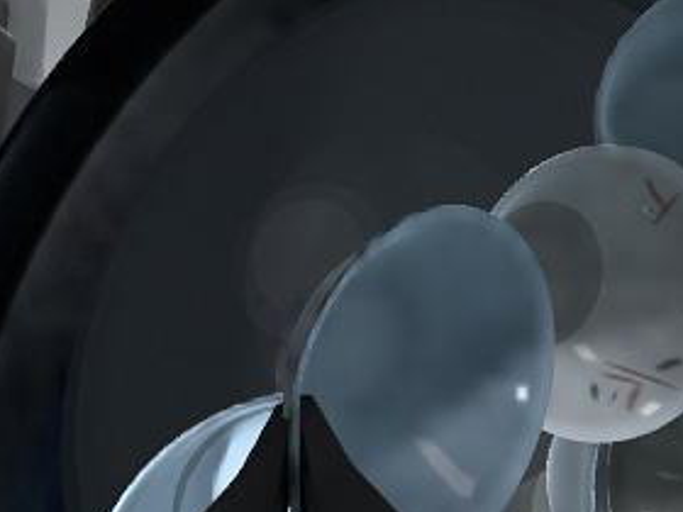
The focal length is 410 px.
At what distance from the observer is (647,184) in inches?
9.15

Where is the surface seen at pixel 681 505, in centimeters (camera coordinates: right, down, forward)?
(20.7, 15.2, 29.8)

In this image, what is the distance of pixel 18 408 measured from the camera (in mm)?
143

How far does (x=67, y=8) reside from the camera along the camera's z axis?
1.924 ft

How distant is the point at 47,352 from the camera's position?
0.155 m

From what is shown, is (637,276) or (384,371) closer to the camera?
(384,371)

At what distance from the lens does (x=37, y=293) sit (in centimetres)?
12.9

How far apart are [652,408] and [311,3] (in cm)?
27.0

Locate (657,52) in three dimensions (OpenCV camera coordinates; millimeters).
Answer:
(193, -130, 263)

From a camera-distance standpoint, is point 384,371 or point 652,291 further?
point 652,291

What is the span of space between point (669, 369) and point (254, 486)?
0.858ft

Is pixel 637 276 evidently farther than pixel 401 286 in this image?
Yes

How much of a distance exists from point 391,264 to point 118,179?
0.359ft

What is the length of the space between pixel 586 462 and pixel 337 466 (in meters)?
0.218

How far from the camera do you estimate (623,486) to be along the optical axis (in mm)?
310

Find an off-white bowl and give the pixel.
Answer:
(647, 313)

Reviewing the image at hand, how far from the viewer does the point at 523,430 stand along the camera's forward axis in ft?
0.529

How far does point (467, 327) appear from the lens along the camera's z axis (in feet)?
0.560
